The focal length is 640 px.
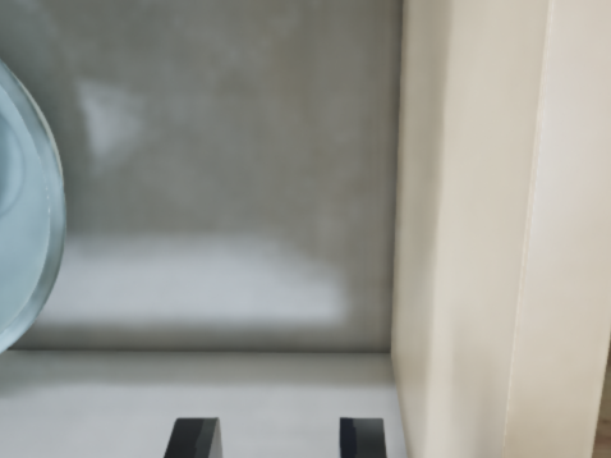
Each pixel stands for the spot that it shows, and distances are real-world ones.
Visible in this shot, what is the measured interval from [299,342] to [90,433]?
0.128m

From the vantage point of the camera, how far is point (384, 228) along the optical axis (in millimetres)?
360

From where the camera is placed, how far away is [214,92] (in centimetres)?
34.3

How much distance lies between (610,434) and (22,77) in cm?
89.9

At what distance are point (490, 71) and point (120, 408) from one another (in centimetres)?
26.5

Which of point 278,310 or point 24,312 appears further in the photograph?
point 278,310

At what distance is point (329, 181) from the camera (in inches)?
13.93

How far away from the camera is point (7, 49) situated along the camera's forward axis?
0.343m

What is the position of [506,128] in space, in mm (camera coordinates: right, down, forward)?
(39, -20, 125)

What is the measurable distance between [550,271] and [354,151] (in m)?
0.241

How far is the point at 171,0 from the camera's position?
0.331 m

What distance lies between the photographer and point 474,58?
0.156m

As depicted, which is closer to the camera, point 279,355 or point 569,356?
point 569,356

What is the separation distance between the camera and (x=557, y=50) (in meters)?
0.103

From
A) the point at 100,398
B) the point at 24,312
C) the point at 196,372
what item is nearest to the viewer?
the point at 24,312

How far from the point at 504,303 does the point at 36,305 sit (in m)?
0.234

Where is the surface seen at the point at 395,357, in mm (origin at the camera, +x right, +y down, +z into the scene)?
(51, 73, 362)

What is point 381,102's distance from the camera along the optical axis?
1.117 ft

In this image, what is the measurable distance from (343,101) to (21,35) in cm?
17.0

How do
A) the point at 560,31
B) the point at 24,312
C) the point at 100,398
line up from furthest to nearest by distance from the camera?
the point at 100,398, the point at 24,312, the point at 560,31

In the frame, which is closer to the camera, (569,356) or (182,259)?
(569,356)

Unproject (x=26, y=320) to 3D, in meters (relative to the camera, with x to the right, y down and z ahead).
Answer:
(-0.128, 0.042, 0.297)

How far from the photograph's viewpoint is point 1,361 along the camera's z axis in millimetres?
381
